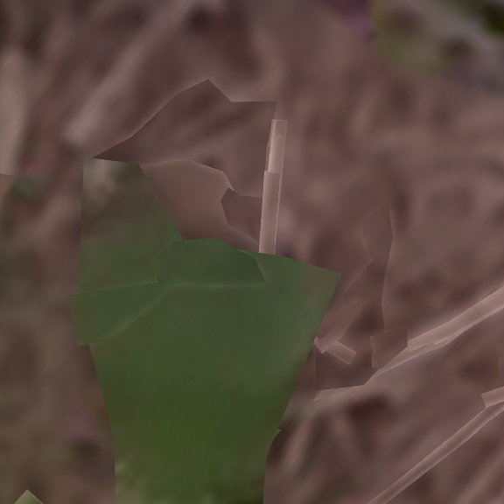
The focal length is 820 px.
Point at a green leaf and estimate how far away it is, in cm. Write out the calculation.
Location: (213, 331)
Edges: (73, 327), (307, 355)
Size in pixels = sqrt((307 - 73)^2 + (355 - 327)^2) = 236 px
Actual size: about 4.5 cm
Depth = focal length * actual size / size in pixels = 820 * 4.5 / 236 = 15.6 cm
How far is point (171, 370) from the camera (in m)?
0.151
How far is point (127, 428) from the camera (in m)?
0.143
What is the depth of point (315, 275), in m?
0.171
